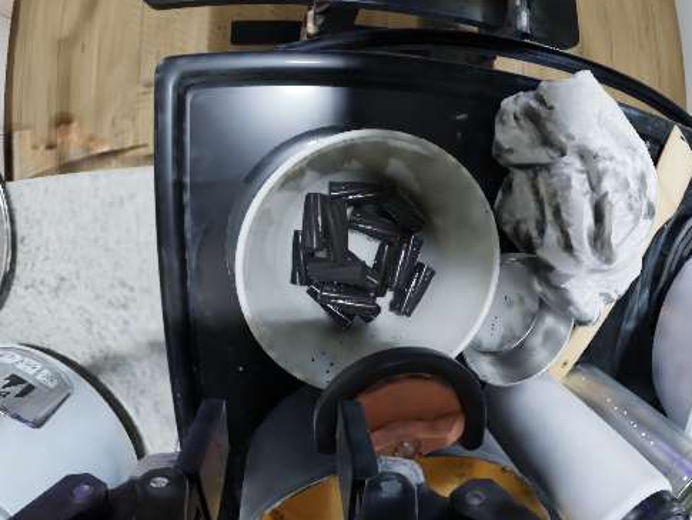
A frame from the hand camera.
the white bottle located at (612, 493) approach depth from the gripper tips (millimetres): 20
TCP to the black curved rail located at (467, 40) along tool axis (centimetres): 24.9
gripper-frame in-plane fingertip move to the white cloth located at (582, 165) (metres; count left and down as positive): [-0.212, -0.100]
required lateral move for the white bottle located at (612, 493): right
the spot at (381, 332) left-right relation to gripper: right
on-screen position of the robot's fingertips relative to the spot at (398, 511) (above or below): above
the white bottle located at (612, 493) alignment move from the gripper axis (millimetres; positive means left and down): [-193, 86]
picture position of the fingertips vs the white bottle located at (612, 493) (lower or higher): higher
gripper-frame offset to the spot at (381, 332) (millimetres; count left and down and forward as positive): [-66, 32, 161]
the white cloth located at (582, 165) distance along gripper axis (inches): 5.5
